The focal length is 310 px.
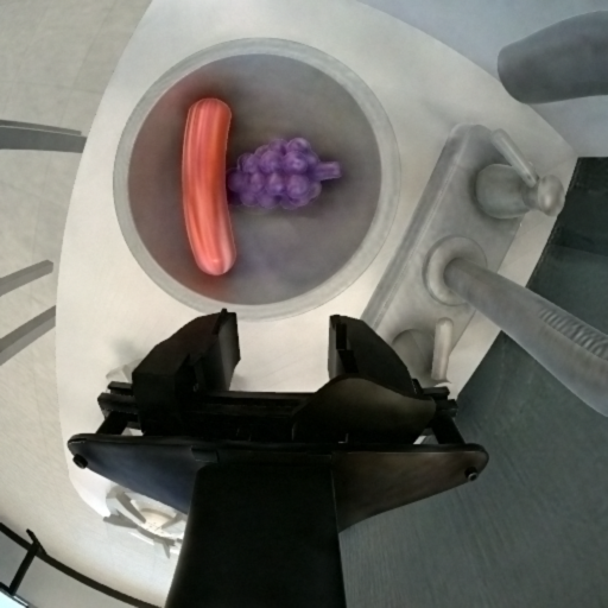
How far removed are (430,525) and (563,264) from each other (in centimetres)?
25.4

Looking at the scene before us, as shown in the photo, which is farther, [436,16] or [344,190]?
[344,190]

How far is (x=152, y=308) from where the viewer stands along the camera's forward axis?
17.5 centimetres

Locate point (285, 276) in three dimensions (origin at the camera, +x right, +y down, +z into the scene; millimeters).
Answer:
(-11, -17, 193)

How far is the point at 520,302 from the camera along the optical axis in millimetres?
88

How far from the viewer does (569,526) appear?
9.8 cm

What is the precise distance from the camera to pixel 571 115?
107 millimetres

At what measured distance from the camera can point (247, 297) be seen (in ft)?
0.59

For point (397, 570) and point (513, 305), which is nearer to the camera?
point (513, 305)

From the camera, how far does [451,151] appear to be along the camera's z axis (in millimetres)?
136

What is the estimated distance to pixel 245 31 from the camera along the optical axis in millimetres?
120

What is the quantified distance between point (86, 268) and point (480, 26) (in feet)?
0.86

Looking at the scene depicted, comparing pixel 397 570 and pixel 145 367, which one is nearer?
pixel 145 367

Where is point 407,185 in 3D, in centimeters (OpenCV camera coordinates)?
(5.5, -6.3, 15.1)

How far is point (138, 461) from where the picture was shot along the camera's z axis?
0.06m

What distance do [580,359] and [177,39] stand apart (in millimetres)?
225

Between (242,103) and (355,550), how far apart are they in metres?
0.46
